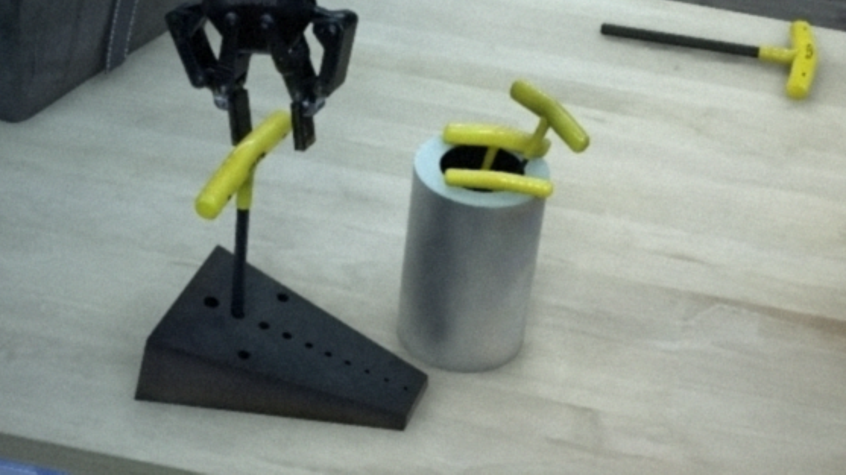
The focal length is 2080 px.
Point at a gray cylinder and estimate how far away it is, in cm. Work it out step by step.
Location: (451, 305)
Endpoints: (404, 247), (535, 267)
Size in pixels = √((535 - 404)² + (267 - 247)²) = 133 px
Physical size ≈ 10.0 cm
Depth = focal length × physical size / size in pixels = 2080 × 10.0 / 133 = 156.4 cm
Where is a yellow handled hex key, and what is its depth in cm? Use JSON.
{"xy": [257, 146], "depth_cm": 146.7}
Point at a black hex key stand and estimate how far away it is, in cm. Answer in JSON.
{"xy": [202, 342], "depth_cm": 151.4}
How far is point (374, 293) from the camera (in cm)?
165.3
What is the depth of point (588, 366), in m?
1.607
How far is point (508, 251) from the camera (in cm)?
152.6
